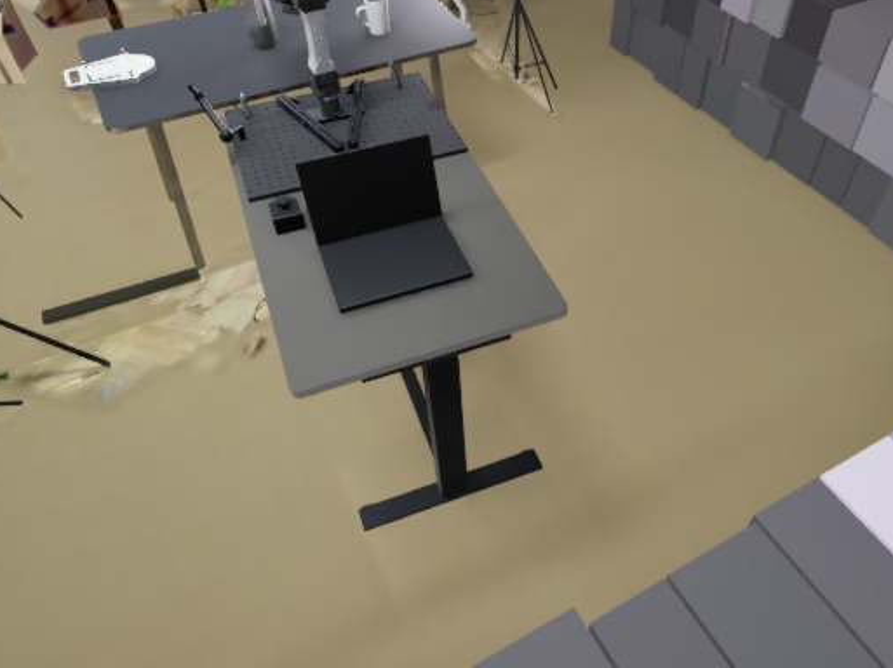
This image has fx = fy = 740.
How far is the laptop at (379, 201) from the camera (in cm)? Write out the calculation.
Actual size ≈ 38.6 cm
Endpoints: (364, 147), (405, 295)
Size in pixels = √((405 - 364)² + (295 - 147)²) = 154 px
Depth = focal length · actual size / size in pixels = 740 · 38.6 / 154 = 185.5 cm
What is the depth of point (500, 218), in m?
2.03
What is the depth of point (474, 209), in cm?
205.2
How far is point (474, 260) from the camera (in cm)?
191.2
